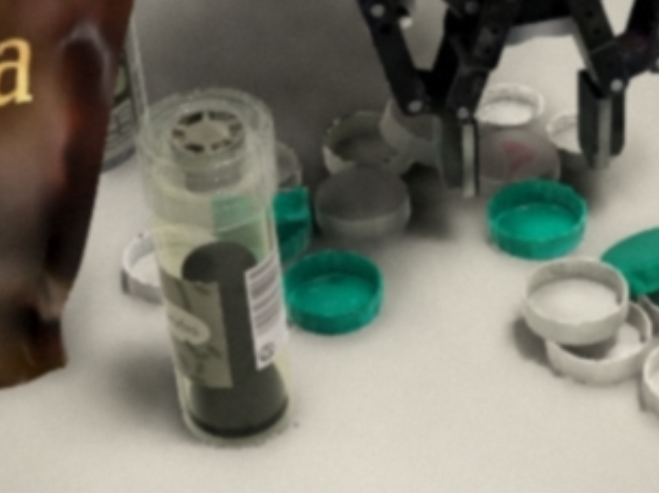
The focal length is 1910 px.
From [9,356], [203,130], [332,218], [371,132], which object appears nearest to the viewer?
[203,130]

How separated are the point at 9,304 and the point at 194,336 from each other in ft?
0.322

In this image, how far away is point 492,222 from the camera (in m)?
0.781

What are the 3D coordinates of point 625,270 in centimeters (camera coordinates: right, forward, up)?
(11.4, 73.6, -0.9)

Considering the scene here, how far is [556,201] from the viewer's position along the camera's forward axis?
2.634ft

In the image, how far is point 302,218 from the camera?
0.777 m

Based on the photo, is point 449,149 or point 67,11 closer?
point 67,11

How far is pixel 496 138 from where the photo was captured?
2.711 feet

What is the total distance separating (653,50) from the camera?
738 mm

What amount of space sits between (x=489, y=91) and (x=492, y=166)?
0.063 m

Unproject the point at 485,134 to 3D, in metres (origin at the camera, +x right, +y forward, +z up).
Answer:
(0.069, 0.845, 0.050)

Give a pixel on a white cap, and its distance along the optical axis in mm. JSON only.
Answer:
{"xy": [599, 304], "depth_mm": 732}

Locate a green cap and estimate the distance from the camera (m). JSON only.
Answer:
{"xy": [528, 212], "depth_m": 0.802}

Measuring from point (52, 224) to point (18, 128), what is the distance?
0.040 metres

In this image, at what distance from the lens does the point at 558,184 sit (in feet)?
2.617

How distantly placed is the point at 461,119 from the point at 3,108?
0.584 ft

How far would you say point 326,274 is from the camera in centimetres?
77.9

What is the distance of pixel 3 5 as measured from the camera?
0.669m

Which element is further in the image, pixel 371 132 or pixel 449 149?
pixel 371 132
